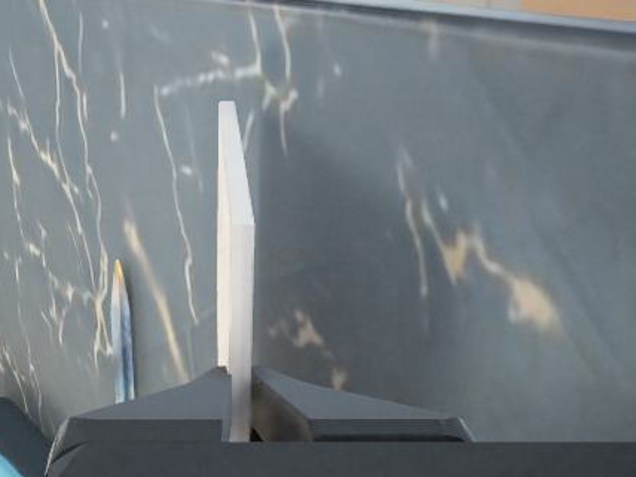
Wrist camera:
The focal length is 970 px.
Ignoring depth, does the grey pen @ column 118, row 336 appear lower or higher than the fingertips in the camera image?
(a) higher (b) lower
a
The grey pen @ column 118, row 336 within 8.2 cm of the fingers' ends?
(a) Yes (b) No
b
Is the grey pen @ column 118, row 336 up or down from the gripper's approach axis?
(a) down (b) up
a
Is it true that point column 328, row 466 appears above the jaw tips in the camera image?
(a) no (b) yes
a
